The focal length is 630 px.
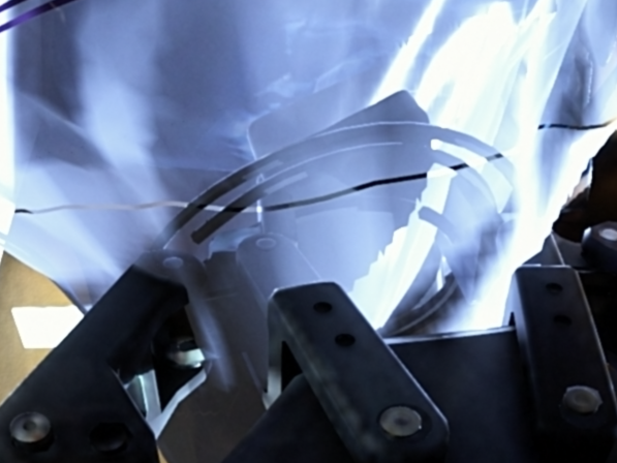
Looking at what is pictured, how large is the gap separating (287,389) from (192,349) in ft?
0.097

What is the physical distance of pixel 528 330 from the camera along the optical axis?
9.4cm

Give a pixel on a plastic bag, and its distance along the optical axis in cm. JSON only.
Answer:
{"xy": [96, 30], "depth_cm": 9.2}

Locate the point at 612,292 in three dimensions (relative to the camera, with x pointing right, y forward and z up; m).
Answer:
(0.065, 0.126, -0.015)

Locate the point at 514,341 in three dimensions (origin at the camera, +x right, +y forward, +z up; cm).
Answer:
(3.5, 10.3, -1.9)

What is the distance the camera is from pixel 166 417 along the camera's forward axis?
116mm

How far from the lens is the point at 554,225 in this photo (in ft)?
2.125

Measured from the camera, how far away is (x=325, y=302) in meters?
0.099

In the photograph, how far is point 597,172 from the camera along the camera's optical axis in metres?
0.576

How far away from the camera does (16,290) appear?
0.407m

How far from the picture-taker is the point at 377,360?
0.087 metres

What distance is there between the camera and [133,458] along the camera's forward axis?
7.6 centimetres
